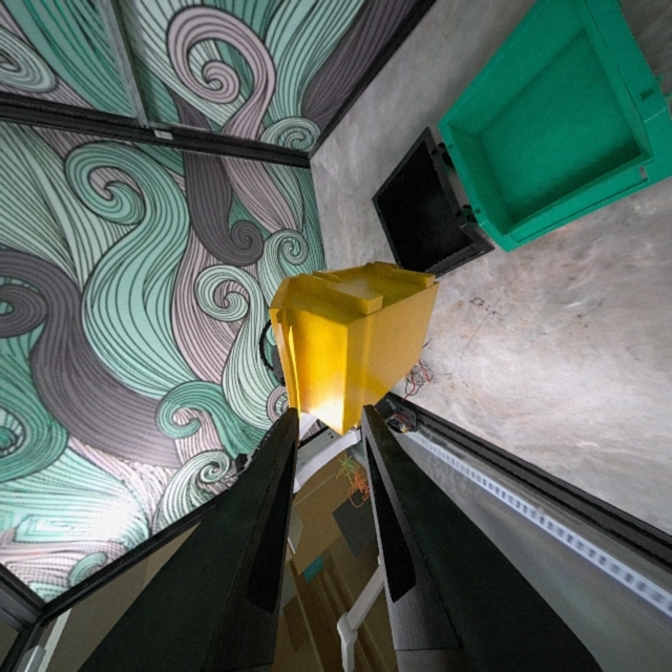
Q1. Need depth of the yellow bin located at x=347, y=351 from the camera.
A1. The yellow bin located at x=347, y=351 appears at a camera distance of 4.6 inches.

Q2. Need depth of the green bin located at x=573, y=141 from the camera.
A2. The green bin located at x=573, y=141 appears at a camera distance of 8.4 inches.

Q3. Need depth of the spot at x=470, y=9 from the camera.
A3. The spot at x=470, y=9 appears at a camera distance of 9.7 inches.

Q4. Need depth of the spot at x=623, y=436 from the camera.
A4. The spot at x=623, y=436 appears at a camera distance of 9.7 inches.

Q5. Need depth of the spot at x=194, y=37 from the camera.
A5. The spot at x=194, y=37 appears at a camera distance of 12.0 inches.

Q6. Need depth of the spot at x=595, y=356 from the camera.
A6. The spot at x=595, y=356 appears at a camera distance of 9.7 inches.

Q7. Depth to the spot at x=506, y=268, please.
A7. In this image, the depth of the spot at x=506, y=268 is roughly 11.5 inches.

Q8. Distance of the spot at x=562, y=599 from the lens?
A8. From the lens, the spot at x=562, y=599 is about 14.3 inches away.

